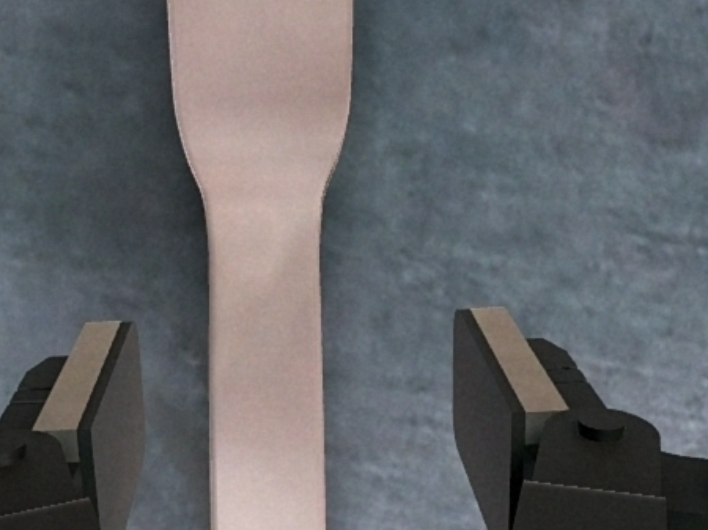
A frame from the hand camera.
Looking at this photo, is the pale pink brush @ 268,488 farther from the camera than point 387,183? Nope.
the camera and point 696,360 more than 590 mm apart? Nope.
What's the depth to point 165,433, in mm? Number only. 244
hey which is further back, point 383,214 or point 589,505 point 383,214
How much is the distance from point 24,493 to the pale pink brush @ 268,488, in mm? Number only. 105
